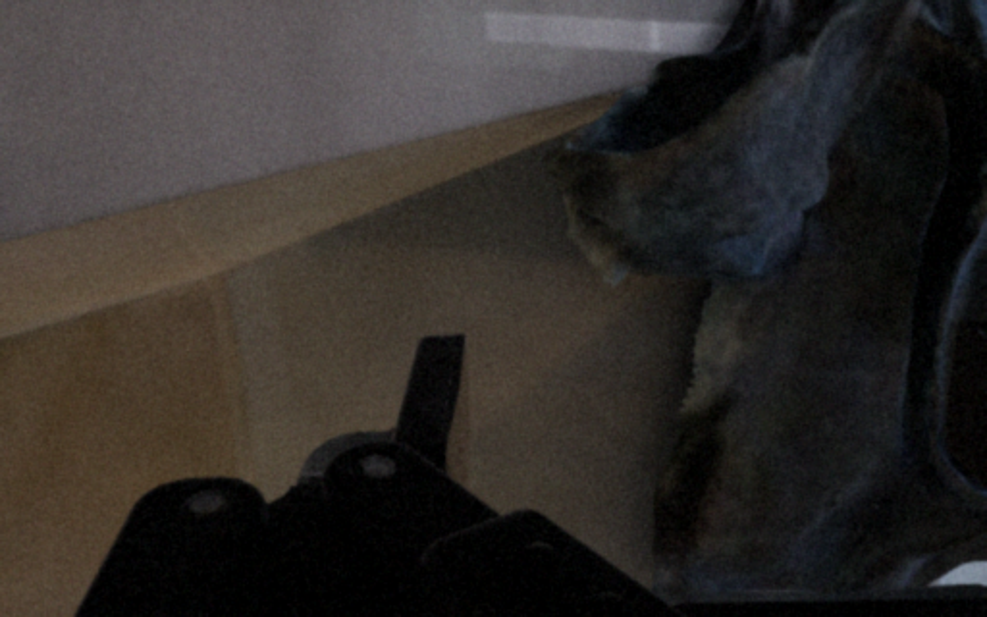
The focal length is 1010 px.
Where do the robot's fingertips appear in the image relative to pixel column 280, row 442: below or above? above
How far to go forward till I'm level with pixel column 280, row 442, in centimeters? around 12.9 centimeters
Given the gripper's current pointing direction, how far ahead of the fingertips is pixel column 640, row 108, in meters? around 0.083 meters
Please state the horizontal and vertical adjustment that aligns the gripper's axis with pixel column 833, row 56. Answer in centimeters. right by 4.7 centimeters; up by 3.5 centimeters
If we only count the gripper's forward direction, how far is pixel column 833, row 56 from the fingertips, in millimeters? around 96 millimeters
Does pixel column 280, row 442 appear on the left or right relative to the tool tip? left
